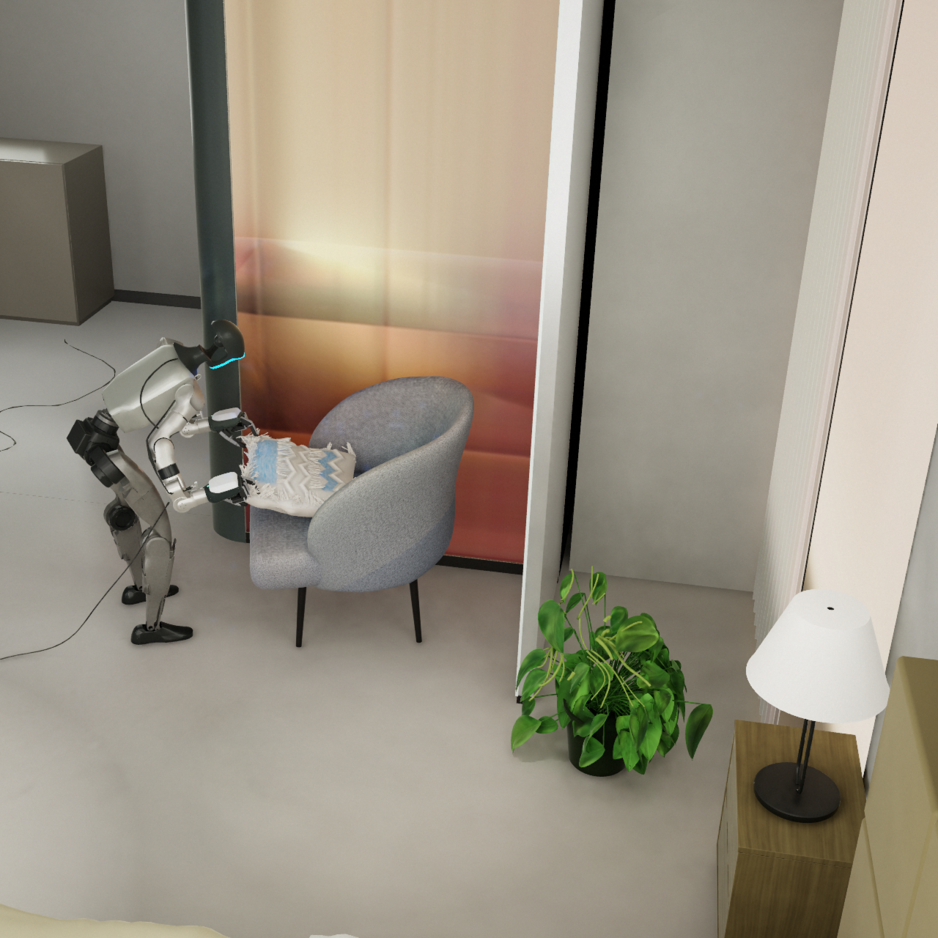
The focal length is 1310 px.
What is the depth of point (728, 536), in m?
4.799
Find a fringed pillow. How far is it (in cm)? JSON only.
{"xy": [300, 490], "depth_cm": 424.1}
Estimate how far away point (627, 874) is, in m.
3.516
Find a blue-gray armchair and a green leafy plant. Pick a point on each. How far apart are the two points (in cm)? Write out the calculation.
Blue-gray armchair: at (366, 526), depth ≈ 413.6 cm
Green leafy plant: at (612, 708), depth ≈ 383.1 cm
Gap across the image ≈ 90.6 cm
Depth gap = 413.6 - 383.1 = 30.5 cm
Total distance = √(gap across the image² + depth gap²) = √(90.6² + 30.5²) = 95.6 cm
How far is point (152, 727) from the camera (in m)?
4.012
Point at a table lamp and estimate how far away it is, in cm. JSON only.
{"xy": [814, 629], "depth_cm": 283.1}
